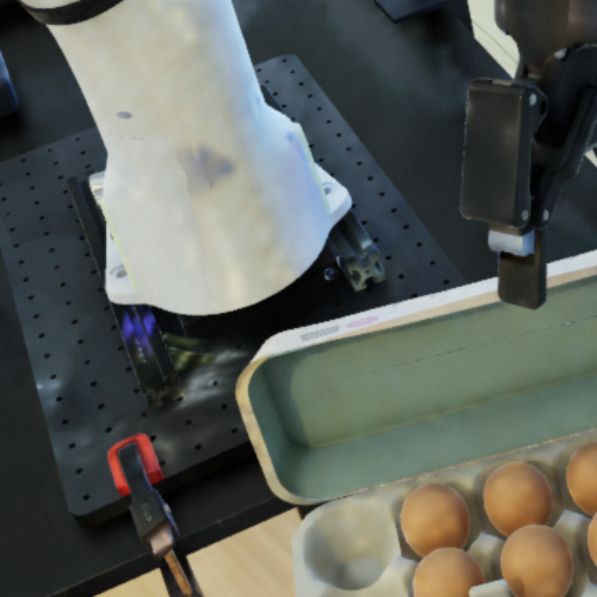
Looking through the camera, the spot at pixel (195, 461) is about 0.87 m away.
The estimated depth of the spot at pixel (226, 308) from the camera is 0.92 m.
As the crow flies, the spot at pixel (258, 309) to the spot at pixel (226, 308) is 0.04 m.
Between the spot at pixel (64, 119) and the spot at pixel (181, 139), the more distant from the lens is the spot at pixel (64, 119).
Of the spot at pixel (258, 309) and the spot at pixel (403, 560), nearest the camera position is the spot at pixel (403, 560).
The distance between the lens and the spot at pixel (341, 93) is 1.19 m.
